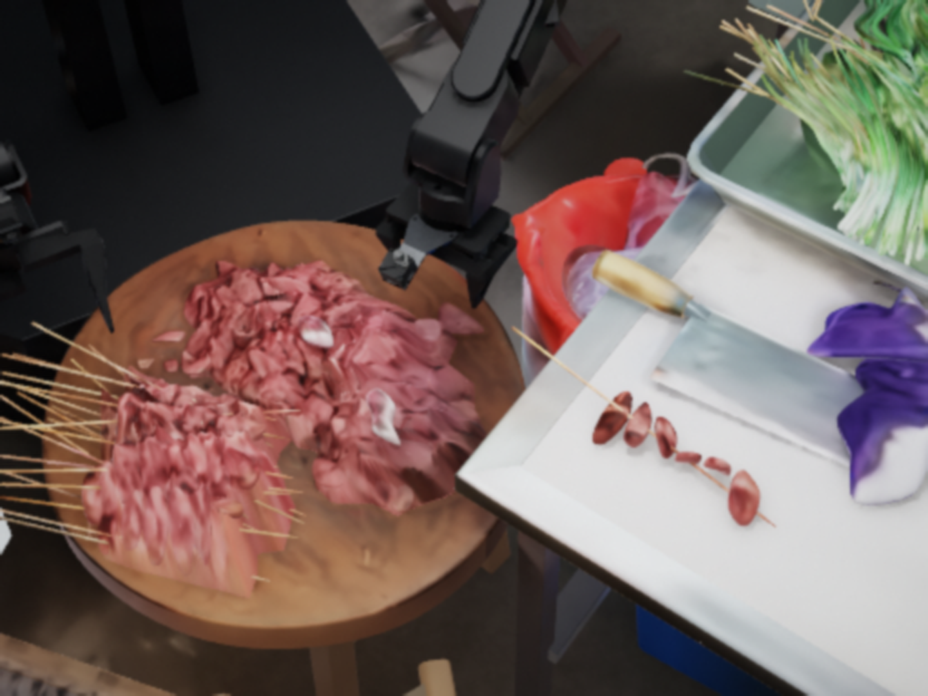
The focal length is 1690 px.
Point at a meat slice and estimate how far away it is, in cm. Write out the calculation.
Pixel: (466, 323)
Opposite edges: (438, 312), (480, 333)
Span in the image = √((480 - 438)² + (333 - 312)²) = 47 px
Actual span ≈ 4.9 cm
Depth = focal length × actual span / span in the image = 1690 × 4.9 / 47 = 176.2 cm
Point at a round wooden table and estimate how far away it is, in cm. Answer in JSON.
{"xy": [367, 548], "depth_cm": 159.4}
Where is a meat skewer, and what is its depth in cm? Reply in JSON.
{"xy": [620, 412], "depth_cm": 147.4}
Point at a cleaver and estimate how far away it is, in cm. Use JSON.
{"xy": [711, 345], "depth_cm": 153.4}
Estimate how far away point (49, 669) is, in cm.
164.8
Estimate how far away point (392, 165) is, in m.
2.017
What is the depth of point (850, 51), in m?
1.624
